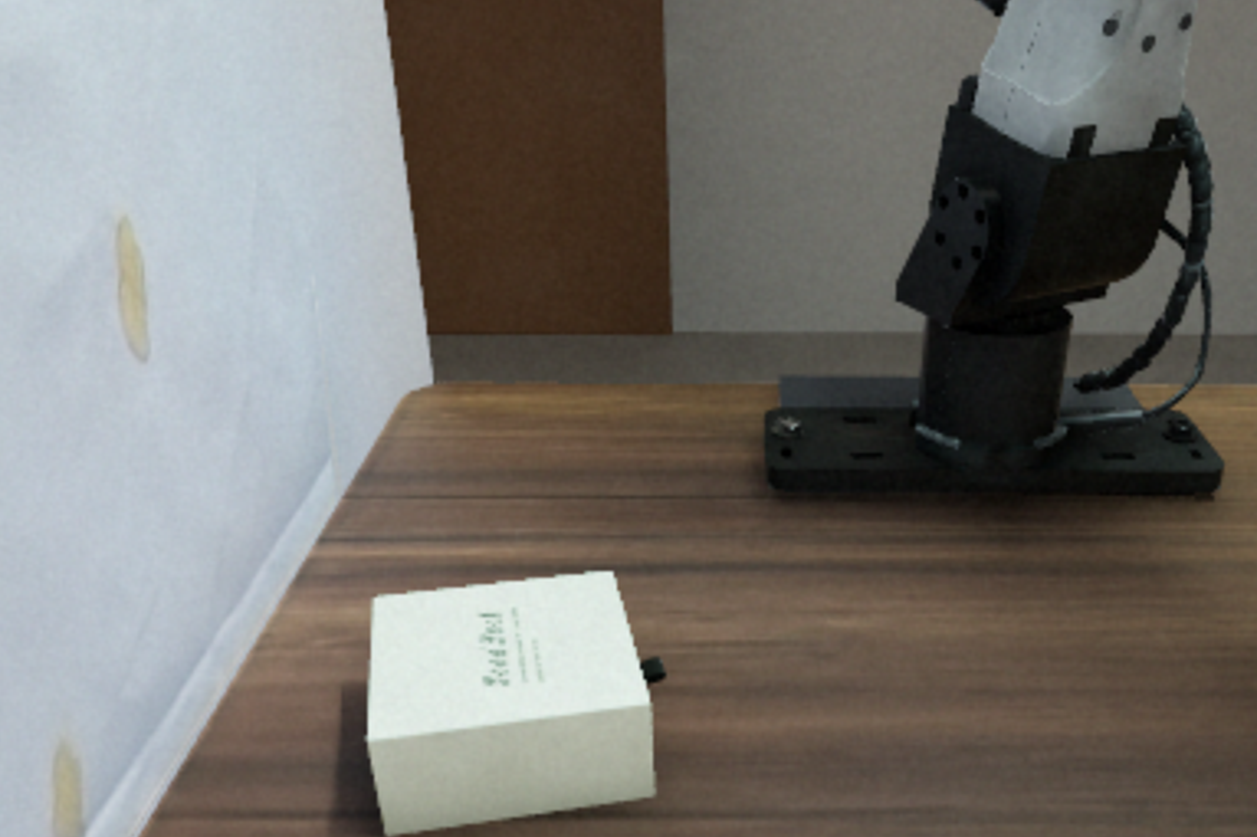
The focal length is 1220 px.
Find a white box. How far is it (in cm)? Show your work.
Location: (556, 720)
Endpoints: (368, 718), (646, 687)
Span in the image = sqrt((646 - 368)^2 + (718 - 687)^2) = 280 px
Physical span: about 7.8 cm
Distance from the camera = focal length * physical span / span in the image = 1220 * 7.8 / 280 = 34.0 cm
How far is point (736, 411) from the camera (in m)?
0.618
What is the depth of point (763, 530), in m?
0.508
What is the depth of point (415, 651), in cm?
36.7
